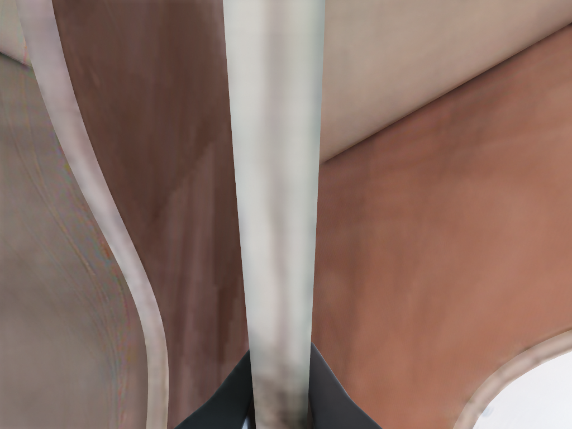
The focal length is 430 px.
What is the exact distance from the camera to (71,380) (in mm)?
324

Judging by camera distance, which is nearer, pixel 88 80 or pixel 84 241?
pixel 88 80

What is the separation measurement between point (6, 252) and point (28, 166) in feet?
0.239

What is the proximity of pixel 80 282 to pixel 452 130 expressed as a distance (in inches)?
12.49

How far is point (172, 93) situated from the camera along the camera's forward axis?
18.9 centimetres

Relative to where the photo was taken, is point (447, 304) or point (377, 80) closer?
point (447, 304)

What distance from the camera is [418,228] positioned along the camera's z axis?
32.5cm

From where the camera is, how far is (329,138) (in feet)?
1.382

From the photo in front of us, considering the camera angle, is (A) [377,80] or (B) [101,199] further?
(A) [377,80]

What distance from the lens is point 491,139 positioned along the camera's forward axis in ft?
0.993

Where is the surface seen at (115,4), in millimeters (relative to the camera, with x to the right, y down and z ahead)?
(-55, -68, 139)

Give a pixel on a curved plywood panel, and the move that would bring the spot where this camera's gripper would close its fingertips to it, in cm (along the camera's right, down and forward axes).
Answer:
[277, 299], offset (0.0, -2.7, -6.0)

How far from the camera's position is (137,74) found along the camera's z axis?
156 millimetres

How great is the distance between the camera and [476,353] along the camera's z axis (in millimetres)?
256

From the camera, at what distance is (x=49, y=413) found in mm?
309

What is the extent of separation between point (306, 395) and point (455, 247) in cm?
25.3

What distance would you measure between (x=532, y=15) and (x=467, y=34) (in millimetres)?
40

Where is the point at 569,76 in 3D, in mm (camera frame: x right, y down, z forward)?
(179, -87, 275)
